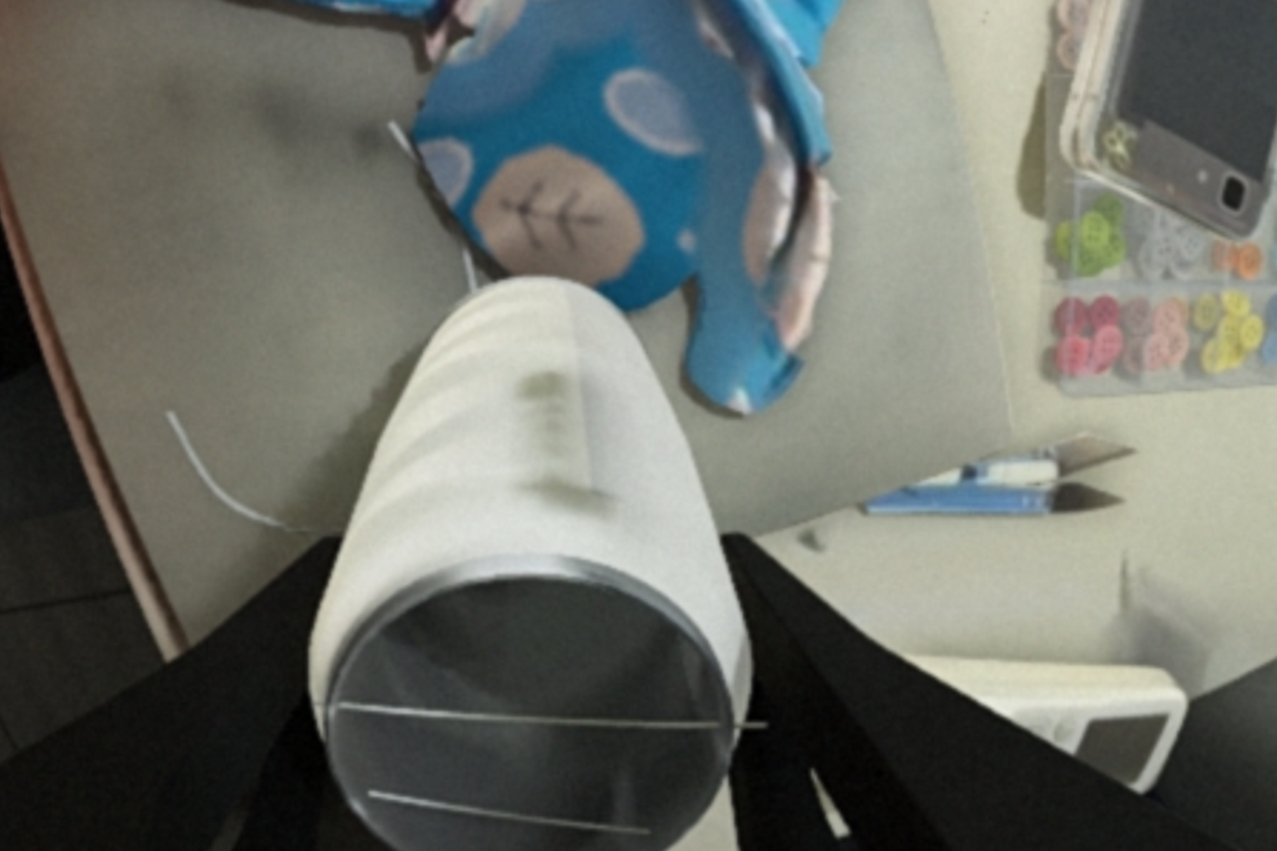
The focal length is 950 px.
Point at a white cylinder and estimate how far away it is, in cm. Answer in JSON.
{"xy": [555, 626], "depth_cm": 14.5}
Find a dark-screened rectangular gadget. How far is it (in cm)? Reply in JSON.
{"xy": [1187, 47], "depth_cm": 20.7}
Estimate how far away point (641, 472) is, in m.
0.10
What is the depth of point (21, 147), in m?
0.23
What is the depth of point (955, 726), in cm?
6.2
